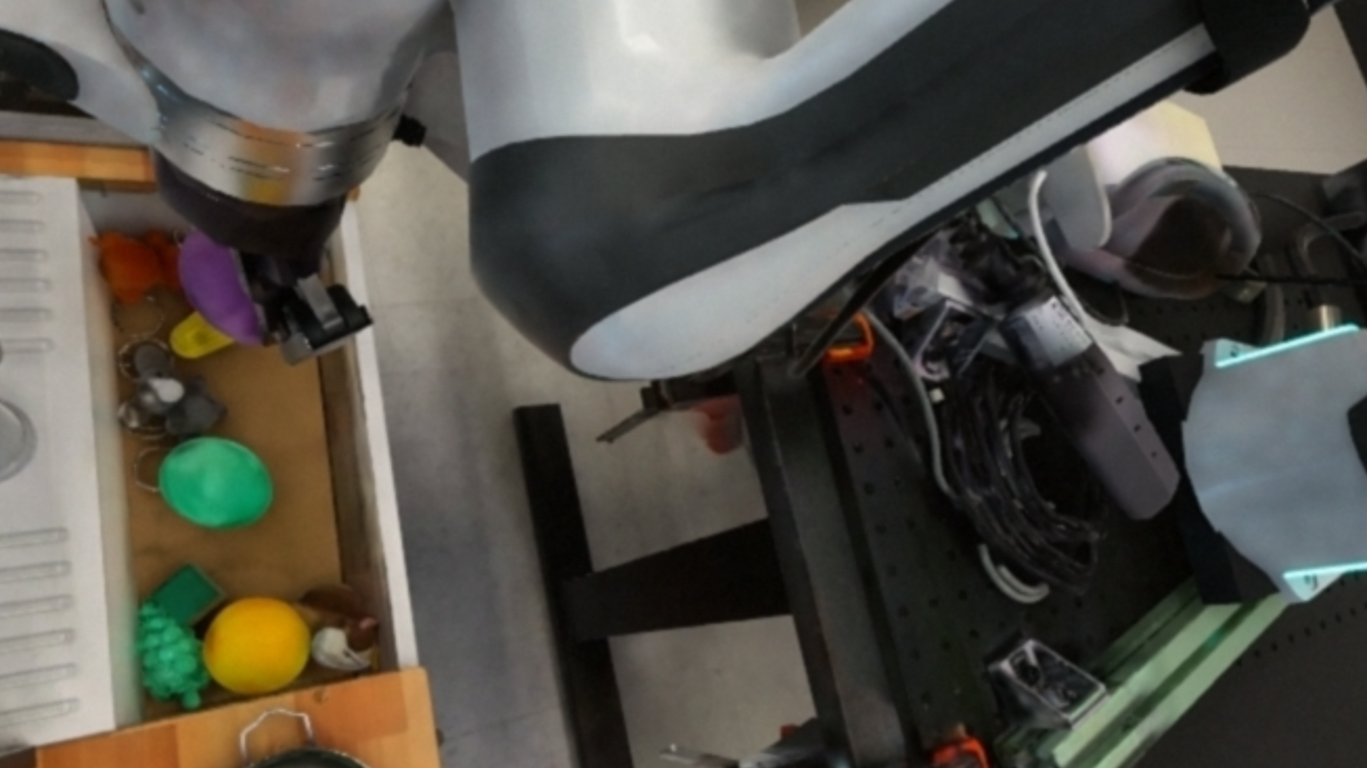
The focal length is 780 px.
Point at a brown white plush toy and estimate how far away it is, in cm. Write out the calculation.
Position in the image: (323, 605)
Edges: (319, 583), (360, 668)
Apparent size = sqrt((360 - 319)**2 + (668 - 583)**2) = 94 px
Real size ~ 6.3 cm
Distance = focal length * real size / apparent size = 780 * 6.3 / 94 = 52.3 cm
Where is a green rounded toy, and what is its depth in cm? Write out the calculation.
Position in the image: (222, 492)
Edges: (215, 437), (215, 527)
Apparent size = 527 - 437 = 90 px
Real size ~ 5.8 cm
Distance = focal length * real size / apparent size = 780 * 5.8 / 90 = 50.3 cm
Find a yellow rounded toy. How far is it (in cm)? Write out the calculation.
Position in the image: (262, 660)
Edges: (222, 612), (290, 681)
Apparent size = sqrt((290 - 222)**2 + (681 - 612)**2) = 97 px
Real size ~ 6.1 cm
Distance = focal length * real size / apparent size = 780 * 6.1 / 97 = 49.1 cm
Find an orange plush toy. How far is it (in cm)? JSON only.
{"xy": [124, 262], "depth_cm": 51.3}
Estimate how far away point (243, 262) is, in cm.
34.2
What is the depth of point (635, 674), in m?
1.152
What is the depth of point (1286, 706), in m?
0.613
